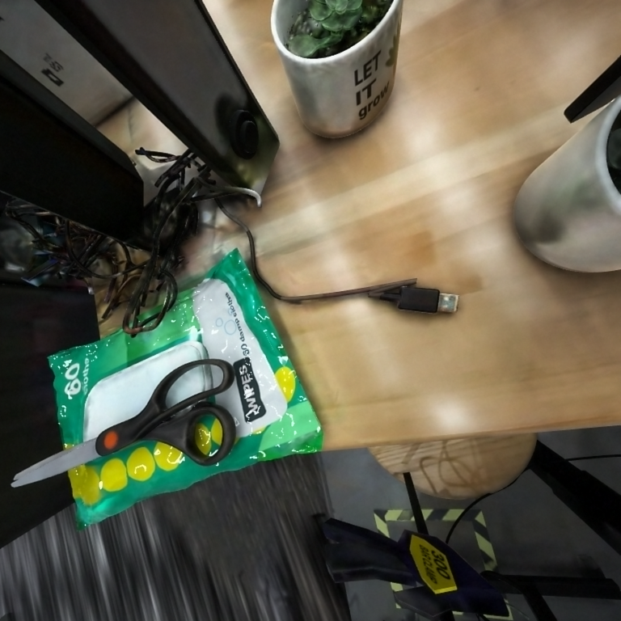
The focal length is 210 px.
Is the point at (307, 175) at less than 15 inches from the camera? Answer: yes
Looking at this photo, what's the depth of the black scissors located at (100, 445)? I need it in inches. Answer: I'd say 6.0 inches.
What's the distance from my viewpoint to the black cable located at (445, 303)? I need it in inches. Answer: 5.7 inches from the camera.
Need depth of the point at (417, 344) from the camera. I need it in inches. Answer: Close to 6.1 inches.
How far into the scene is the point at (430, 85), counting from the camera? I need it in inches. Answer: 6.3 inches, roughly.
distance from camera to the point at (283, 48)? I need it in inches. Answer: Roughly 5.1 inches.
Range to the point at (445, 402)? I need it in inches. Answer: It's roughly 5.9 inches from the lens.
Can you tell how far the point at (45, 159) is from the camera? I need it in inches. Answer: Approximately 4.7 inches.
